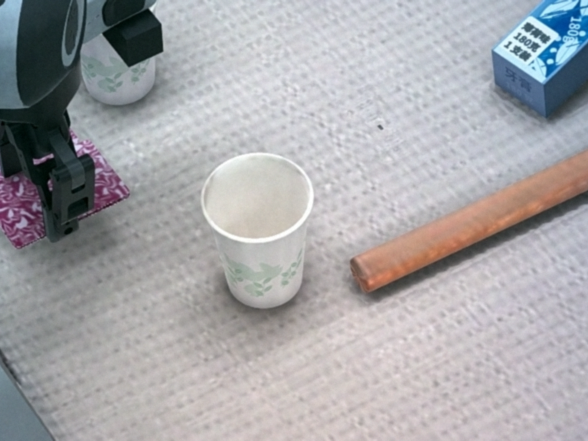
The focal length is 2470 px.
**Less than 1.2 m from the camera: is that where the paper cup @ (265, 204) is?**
No

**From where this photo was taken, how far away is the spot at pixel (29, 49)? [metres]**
Roughly 1.35 m

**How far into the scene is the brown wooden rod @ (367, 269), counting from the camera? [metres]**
Roughly 1.62 m

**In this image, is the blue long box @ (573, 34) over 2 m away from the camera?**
No

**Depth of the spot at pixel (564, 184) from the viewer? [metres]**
Roughly 1.66 m

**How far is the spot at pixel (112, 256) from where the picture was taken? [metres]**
Roughly 1.67 m

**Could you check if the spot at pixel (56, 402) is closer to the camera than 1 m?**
No

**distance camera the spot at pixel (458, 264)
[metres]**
Roughly 1.65 m

